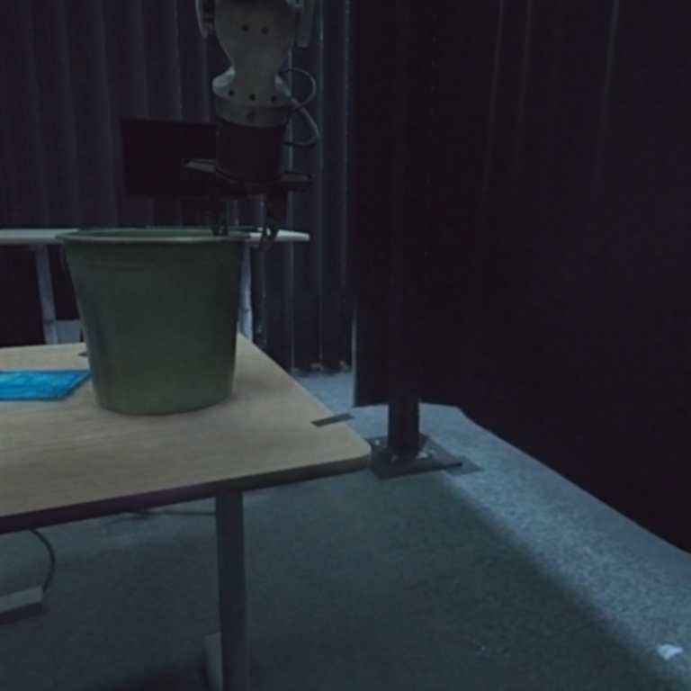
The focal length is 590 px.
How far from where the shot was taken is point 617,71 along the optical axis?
1.222 metres

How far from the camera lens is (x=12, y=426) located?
628mm

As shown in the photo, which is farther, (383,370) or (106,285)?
(383,370)

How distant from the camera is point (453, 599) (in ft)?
4.217

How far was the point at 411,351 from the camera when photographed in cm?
189.3

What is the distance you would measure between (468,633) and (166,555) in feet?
2.385

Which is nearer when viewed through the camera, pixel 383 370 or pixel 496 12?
pixel 496 12

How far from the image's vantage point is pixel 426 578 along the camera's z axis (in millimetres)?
1355

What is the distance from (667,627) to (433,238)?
1181 millimetres

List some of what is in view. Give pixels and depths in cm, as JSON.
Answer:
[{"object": "green waste bin", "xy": [136, 342], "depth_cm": 63.2}, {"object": "flat blue sheet", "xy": [40, 388], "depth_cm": 74.1}]

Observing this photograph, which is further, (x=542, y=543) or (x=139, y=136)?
(x=139, y=136)

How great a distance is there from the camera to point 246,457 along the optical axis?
55.8 cm

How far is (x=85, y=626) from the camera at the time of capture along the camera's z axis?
1.190 m

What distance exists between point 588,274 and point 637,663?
31.47 inches

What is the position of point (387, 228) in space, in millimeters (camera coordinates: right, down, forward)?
(134, -373, 1890)

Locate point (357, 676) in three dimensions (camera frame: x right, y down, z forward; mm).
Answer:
(22, 601, 1073)

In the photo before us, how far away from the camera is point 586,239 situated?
1364mm

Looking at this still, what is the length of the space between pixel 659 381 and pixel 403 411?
89.1cm
